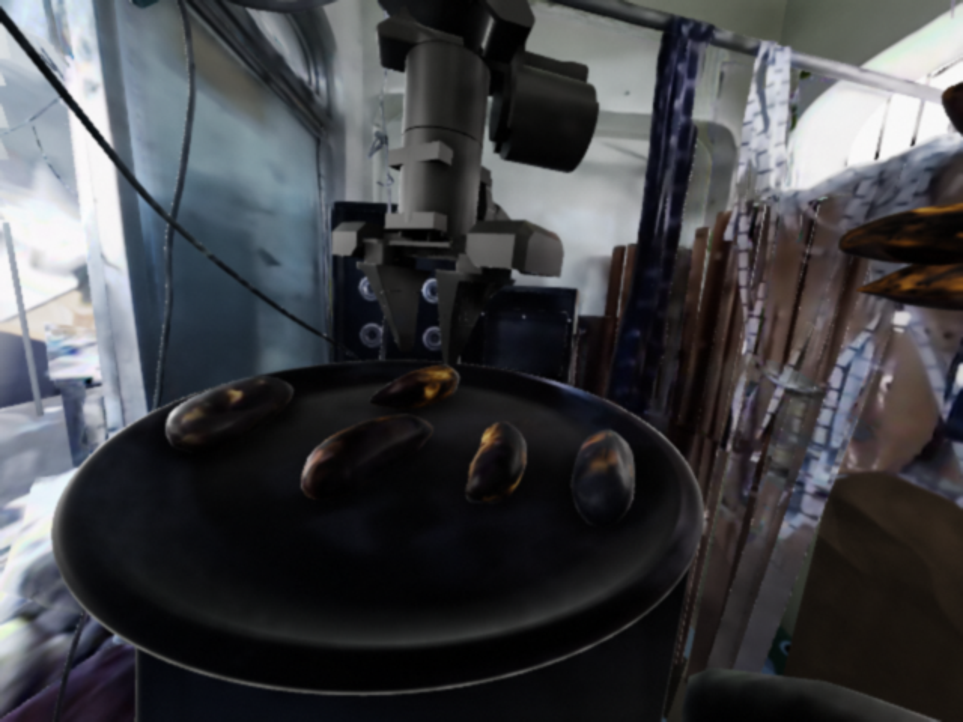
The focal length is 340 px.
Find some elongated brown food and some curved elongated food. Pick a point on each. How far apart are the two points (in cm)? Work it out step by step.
Elongated brown food: at (349, 447), depth ≈ 15.2 cm
Curved elongated food: at (485, 485), depth ≈ 14.7 cm
Difference across the image ≈ 6.2 cm
Depth difference = 15.2 - 14.7 = 0.5 cm
Distance = √(difference across the image² + depth difference²) = √(6.2² + 0.5²) = 6.2 cm
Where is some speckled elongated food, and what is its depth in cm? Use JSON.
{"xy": [422, 394], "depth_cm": 26.0}
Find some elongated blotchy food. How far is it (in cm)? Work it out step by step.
Location: (604, 471)
Opposite edges: (571, 479), (634, 479)
Apparent span = 634 - 571 = 63 px
Real span ≈ 2.8 cm
Depth = focal length × real span / apparent span = 340 × 2.8 / 63 = 15.1 cm
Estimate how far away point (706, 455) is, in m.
1.243
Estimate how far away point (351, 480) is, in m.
0.147
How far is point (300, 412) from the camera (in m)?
0.238
